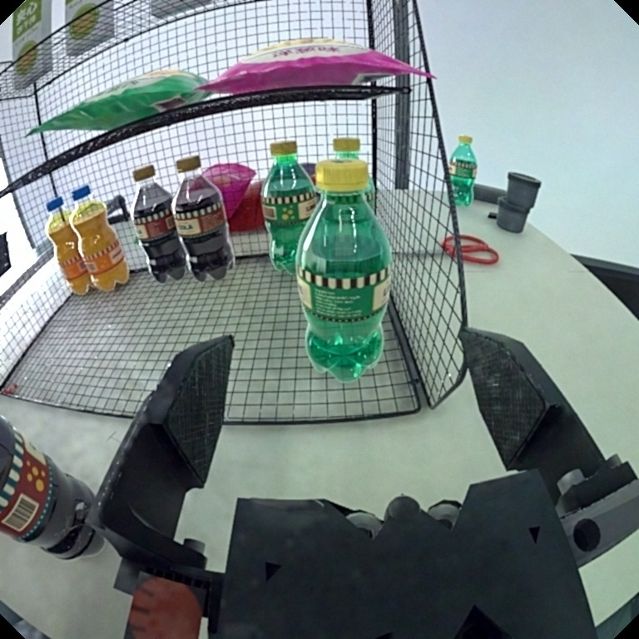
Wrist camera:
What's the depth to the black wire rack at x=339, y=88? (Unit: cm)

The black wire rack at x=339, y=88 sits about 14.5 cm away.

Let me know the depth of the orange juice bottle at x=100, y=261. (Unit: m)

That's 0.334 m.

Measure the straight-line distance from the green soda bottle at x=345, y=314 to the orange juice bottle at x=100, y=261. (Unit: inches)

Just about 14.4 in.

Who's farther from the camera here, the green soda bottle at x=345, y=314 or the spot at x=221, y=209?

The spot at x=221, y=209 is the farther one.

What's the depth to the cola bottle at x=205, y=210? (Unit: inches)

Approximately 11.7 in.

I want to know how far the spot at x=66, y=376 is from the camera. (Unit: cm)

24.5 cm, roughly.

